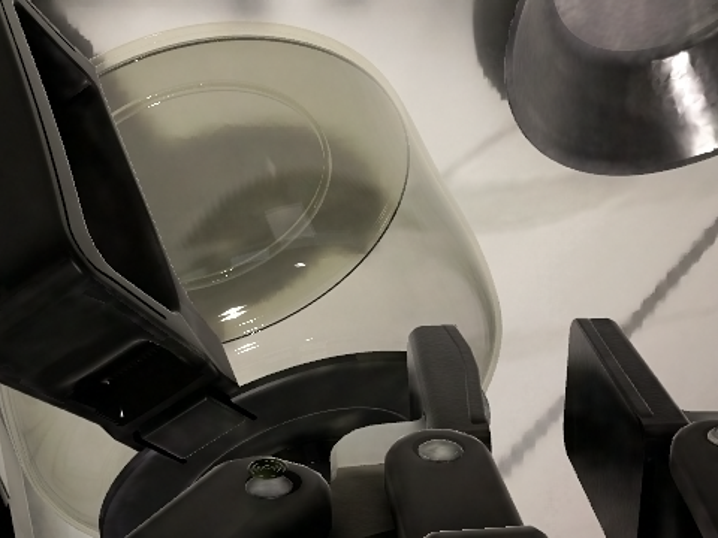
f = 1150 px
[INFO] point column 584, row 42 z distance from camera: 333 millimetres.
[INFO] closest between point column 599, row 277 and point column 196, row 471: Point column 196, row 471.
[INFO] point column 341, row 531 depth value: 119 millimetres.
